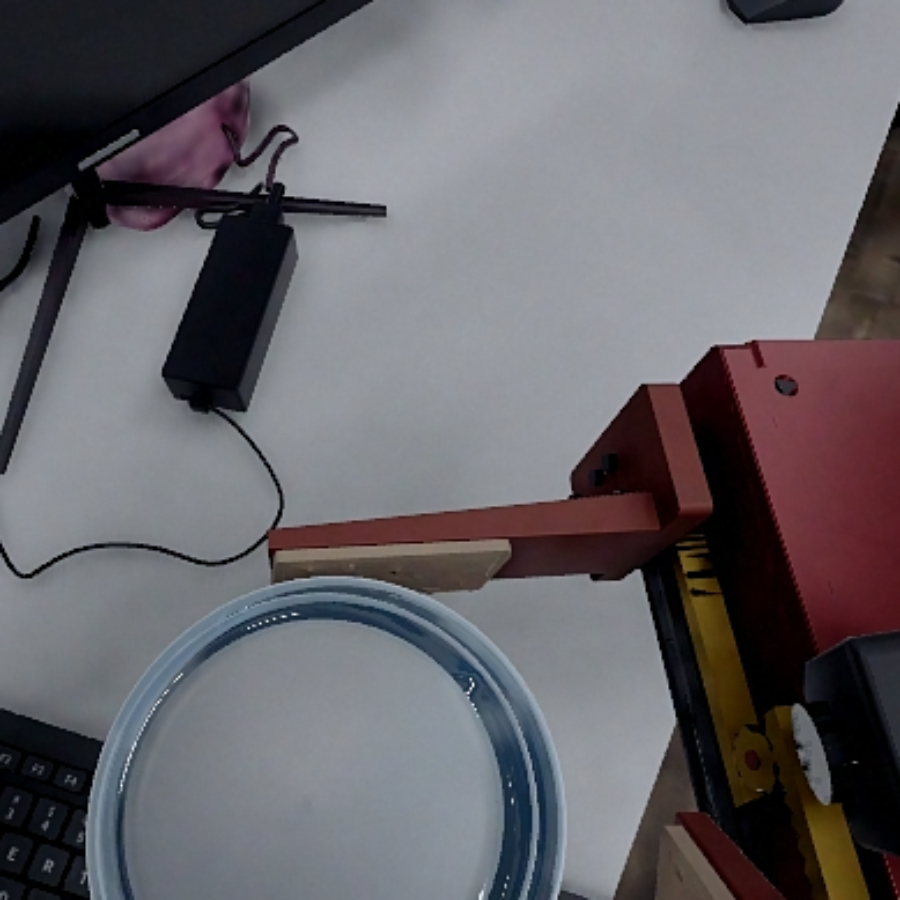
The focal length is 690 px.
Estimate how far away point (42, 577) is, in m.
0.421
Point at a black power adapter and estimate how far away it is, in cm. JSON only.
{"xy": [246, 269], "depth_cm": 46.3}
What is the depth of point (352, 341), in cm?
48.6
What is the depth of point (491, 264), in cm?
51.2
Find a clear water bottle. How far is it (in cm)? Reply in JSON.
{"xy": [322, 799], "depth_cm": 7.6}
